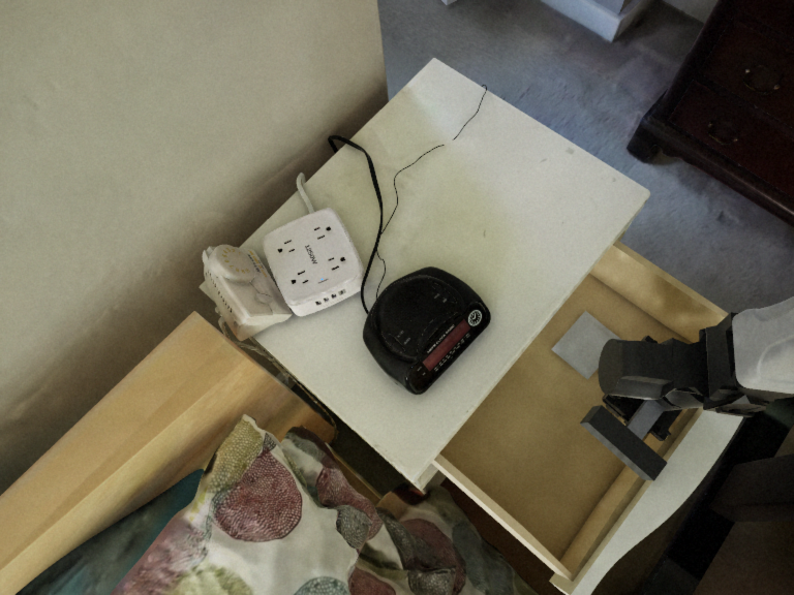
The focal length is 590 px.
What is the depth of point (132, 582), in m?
0.622
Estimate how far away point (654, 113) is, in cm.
140.8
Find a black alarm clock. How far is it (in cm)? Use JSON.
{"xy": [427, 310], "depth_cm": 65.3}
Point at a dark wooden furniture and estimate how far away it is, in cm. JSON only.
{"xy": [700, 105], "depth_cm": 129.9}
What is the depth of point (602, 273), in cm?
87.2
